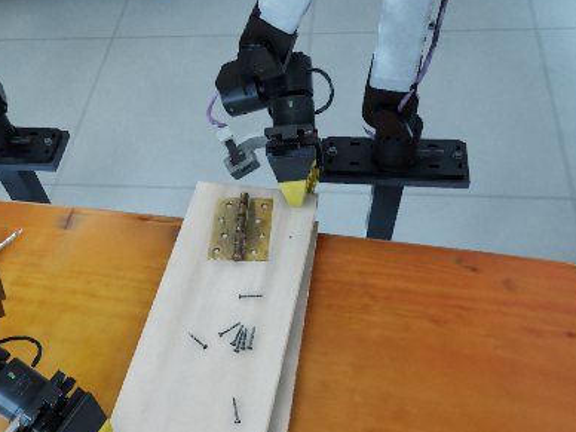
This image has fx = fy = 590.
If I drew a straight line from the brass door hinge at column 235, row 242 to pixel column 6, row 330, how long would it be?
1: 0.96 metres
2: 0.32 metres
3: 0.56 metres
2
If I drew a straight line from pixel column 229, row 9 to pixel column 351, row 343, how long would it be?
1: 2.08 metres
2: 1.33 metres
1
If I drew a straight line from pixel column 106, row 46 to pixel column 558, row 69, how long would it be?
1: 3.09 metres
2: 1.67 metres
2
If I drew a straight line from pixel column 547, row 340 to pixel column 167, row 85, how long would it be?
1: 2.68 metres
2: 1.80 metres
2
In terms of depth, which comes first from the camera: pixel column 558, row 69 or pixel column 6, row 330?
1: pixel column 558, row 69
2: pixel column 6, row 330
2
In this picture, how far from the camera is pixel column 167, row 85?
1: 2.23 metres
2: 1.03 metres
1
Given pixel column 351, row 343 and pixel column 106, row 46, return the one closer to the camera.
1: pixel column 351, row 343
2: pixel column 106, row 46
1
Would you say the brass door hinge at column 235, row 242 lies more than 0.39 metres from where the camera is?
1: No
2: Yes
2
